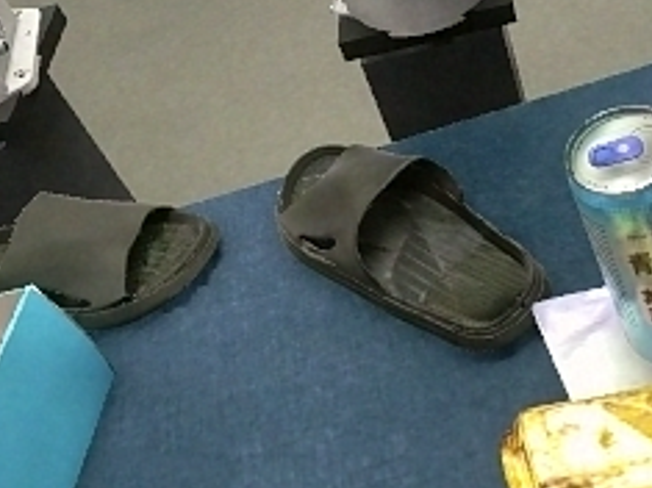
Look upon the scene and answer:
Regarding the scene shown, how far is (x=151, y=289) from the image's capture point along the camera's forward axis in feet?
2.54

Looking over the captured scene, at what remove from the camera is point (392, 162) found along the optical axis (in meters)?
0.71

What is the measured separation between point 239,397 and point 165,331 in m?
0.10

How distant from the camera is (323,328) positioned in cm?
71.7

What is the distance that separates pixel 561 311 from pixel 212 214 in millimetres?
381

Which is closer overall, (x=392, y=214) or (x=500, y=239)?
(x=500, y=239)

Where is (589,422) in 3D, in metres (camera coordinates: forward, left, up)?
(0.435, -0.121, -0.082)

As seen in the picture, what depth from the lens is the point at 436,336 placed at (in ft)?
2.19

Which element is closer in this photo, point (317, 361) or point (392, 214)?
point (317, 361)

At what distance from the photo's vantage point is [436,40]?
0.91m

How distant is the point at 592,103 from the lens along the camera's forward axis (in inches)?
30.51

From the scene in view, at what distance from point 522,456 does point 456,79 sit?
0.54 metres

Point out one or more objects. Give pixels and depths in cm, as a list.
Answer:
- light blue drink can [636,181]: 39.7 cm

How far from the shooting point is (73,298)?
785mm

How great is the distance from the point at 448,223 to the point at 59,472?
306 millimetres

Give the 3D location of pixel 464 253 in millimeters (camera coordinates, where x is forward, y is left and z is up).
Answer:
(695, -101, -7)

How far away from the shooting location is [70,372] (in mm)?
706
